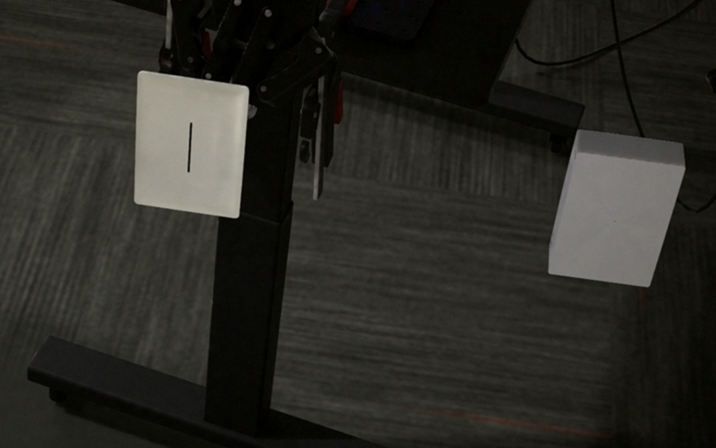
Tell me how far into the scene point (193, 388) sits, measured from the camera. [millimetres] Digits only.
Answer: 2251
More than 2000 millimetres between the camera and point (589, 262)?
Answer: No
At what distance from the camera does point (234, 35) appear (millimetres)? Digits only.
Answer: 1160
